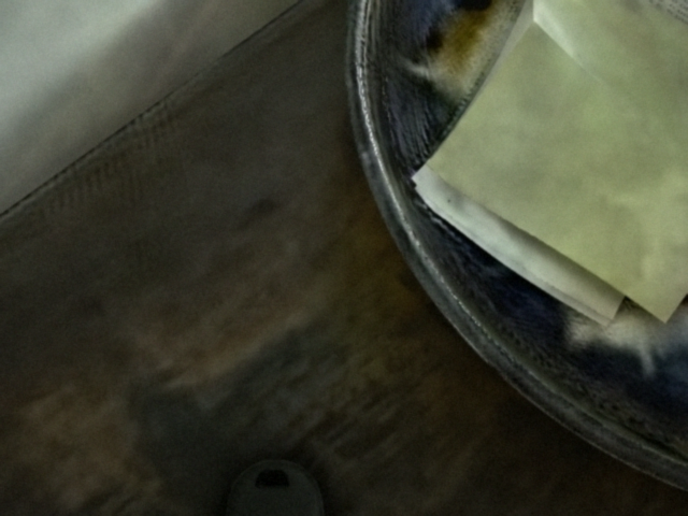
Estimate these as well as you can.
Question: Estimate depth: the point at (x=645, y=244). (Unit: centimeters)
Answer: ~22.0cm.

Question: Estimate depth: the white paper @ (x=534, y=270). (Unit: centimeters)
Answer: ~21.8cm.

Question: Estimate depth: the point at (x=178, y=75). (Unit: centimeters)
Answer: ~25.6cm.

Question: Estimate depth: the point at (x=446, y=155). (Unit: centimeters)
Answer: ~22.4cm.

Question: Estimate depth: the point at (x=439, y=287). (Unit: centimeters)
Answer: ~18.4cm.

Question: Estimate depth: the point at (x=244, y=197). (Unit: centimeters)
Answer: ~24.4cm.

